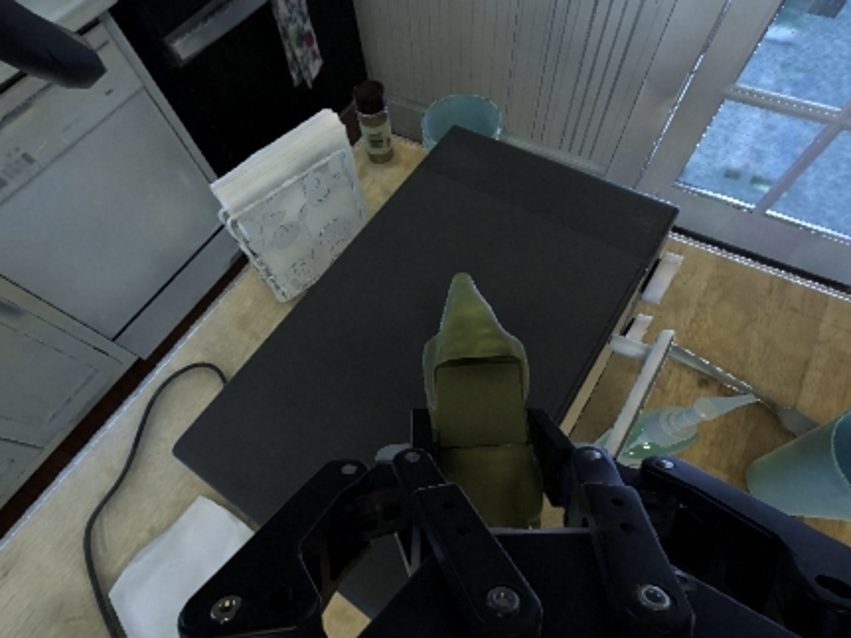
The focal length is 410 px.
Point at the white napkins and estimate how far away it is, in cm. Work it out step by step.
Pixel: (299, 216)
Opposite edges: (241, 247), (357, 170)
Apparent size = √((357 − 241)² + (247 − 170)²) = 139 px
True size ≈ 15.8 cm
Distance = focal length × true size ÷ apparent size = 410 × 15.8 ÷ 139 = 46.6 cm
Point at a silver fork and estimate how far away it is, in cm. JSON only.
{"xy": [802, 423], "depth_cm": 43.3}
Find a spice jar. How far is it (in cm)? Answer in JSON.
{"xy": [368, 103], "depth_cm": 54.9}
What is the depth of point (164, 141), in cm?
122.9
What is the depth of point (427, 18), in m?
1.48
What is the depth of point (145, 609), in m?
0.40
